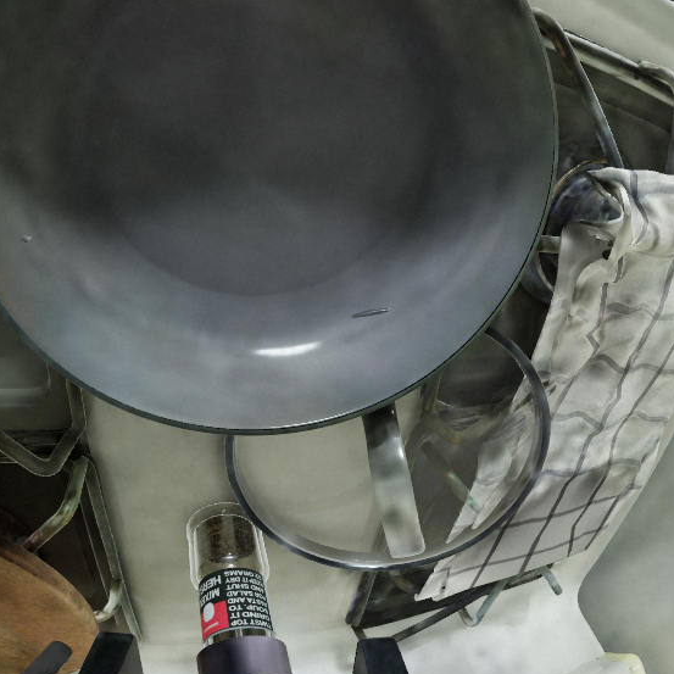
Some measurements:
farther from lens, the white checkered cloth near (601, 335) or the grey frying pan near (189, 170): The white checkered cloth.
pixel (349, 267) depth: 0.19 m.
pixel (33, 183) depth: 0.13 m.
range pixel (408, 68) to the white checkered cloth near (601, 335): 0.16 m.
